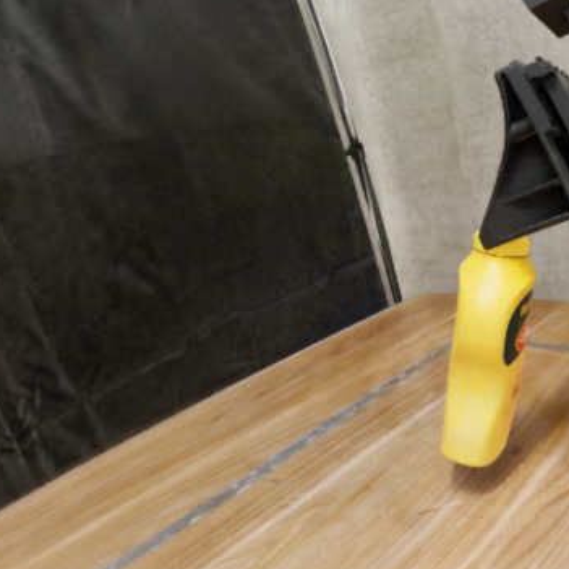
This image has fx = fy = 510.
Say the depth of the surface at (410, 4).
35.7 inches
Please tell me the depth of the surface at (372, 146) as seen from the camera.
43.3 inches
Assess if the yellow mustard bottle seen at (493, 376) is at a larger distance from the camera than the surface at (560, 205).
yes
What is the distance between the surface at (372, 146) and the yellow mustard bottle seen at (493, 376), measured point to point?
33.7 inches
Find the distance between the surface at (307, 222) and the camera.
37.2 inches
please estimate depth for the surface at (115, 258)
27.4 inches
